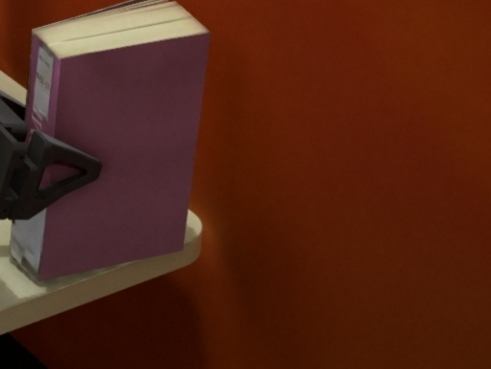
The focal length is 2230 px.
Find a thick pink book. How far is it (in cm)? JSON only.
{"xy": [99, 93], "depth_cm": 167.5}
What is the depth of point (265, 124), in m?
1.742
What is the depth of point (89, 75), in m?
1.663
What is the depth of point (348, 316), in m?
1.715
